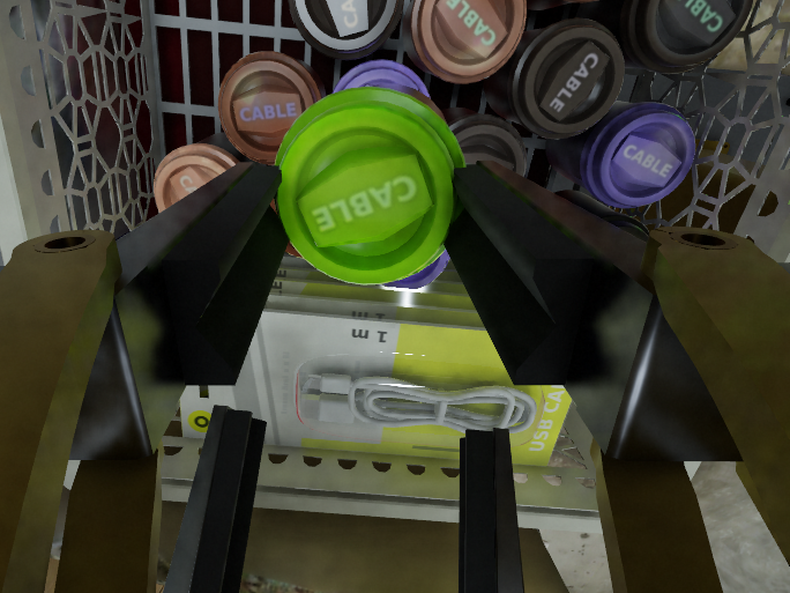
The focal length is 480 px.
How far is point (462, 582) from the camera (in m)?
0.140
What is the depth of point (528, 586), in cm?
24.9
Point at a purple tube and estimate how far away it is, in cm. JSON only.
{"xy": [625, 172], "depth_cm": 23.7}
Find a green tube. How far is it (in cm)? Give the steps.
Pixel: (369, 153)
Opposite edges: (370, 86), (370, 284)
Size in the image = 284 - 86 = 198 px
True size: about 4.8 cm
Depth = focal length * true size / size in the image = 480 * 4.8 / 198 = 11.6 cm
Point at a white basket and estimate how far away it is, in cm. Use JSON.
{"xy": [8, 124], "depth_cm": 17.0}
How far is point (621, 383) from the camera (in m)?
0.056
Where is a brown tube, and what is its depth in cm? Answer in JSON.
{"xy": [486, 15], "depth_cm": 20.8}
